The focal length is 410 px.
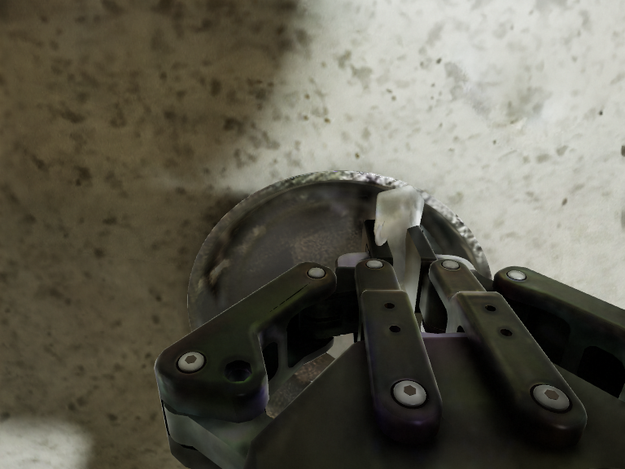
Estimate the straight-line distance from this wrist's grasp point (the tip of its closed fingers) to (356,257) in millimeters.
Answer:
35

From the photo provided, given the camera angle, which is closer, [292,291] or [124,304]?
[292,291]

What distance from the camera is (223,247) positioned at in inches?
7.31

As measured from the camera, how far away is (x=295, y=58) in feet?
0.545

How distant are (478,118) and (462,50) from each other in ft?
0.093

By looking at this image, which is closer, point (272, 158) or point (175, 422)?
point (175, 422)

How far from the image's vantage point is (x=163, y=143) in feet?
0.591

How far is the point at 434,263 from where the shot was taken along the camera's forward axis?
0.130 meters

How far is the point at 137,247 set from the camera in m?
0.200

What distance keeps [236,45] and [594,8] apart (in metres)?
0.138

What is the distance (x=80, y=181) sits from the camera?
0.187 m

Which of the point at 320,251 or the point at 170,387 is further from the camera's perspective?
the point at 320,251

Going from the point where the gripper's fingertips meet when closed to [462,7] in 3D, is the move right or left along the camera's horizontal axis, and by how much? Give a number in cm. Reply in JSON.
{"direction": "right", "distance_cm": 2.6}

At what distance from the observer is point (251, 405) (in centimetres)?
8.4

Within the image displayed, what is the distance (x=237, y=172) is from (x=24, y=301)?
13.3cm

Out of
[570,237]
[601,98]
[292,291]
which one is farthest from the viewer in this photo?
[570,237]

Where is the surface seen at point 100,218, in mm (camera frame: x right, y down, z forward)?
(-99, -7, 194)

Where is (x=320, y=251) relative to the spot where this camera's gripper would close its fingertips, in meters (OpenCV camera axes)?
(-0.028, 0.005, 0.019)

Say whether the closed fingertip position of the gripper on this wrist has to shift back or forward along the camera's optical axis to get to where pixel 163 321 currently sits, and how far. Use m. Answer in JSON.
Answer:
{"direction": "forward", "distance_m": 0.042}

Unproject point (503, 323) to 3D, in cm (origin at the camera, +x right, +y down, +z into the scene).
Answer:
(4.3, 2.0, 9.4)

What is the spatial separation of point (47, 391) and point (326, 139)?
0.212 m

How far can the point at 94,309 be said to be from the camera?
0.214 meters

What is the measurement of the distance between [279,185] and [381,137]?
52mm

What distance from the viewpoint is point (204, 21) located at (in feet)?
0.529

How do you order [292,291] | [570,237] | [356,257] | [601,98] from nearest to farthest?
[292,291], [356,257], [601,98], [570,237]

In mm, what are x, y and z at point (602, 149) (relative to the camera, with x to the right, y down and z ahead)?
(125, -37, 179)

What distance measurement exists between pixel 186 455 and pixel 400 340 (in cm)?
5.4
